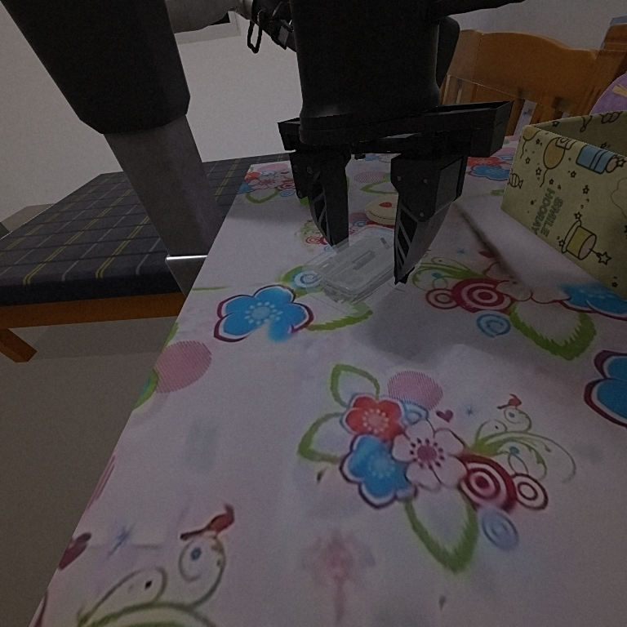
Q: Estimate, in the real 3D scene, the distance from the surface at (259, 34) to the surface at (211, 0). Give it in mm.
A: 116 millimetres
Q: How far apart are the surface at (569, 148) and the surface at (481, 131) in real space, point to point, in mm?
A: 244 millimetres
Q: How far off is the surface at (569, 148) from whoever took this picture, in mm?
A: 271 millimetres
Q: Depth estimate for the surface at (367, 46), please. Give it in mm.
A: 119 millimetres
Q: Let me know the depth of the surface at (211, 0). Give it in mm.
A: 611 millimetres
Q: What distance separates the surface at (585, 243) from the camera, in mm?
A: 274 millimetres
Q: Which is the more distant of the surface at (259, 34) and the surface at (390, 64)?
A: the surface at (259, 34)
